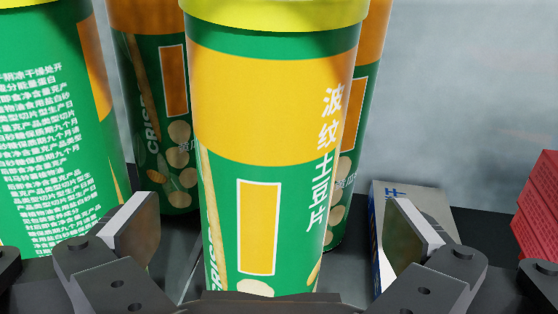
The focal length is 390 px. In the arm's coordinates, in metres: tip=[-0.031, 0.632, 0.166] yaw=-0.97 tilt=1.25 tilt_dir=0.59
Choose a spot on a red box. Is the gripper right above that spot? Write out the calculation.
Red box: pixel (519, 226)
Going straight down, the gripper lands: below the picture
Offset right in the picture ≈ 0.186 m
Offset up in the picture ≈ 0.092 m
Picture right, in the arm's axes = (cos(yaw), sin(yaw)) = (cos(-0.97), sin(-0.97)) = (0.565, -0.825)
Picture up, in the arm's axes = (-sin(yaw), cos(yaw)) = (0.825, 0.565)
Move = offset right * picture right + offset up * picture up = 0.186 * (0.565, -0.825) + 0.092 * (0.825, 0.565) = (0.181, -0.101) m
Target = tip + move = (-0.031, 0.632) + (0.181, -0.101) = (0.150, 0.531) m
Distance to move = sqrt(0.181^2 + (-0.101)^2) = 0.207 m
Lined up (within 0.02 m)? 0.207 >= 0.02, so no
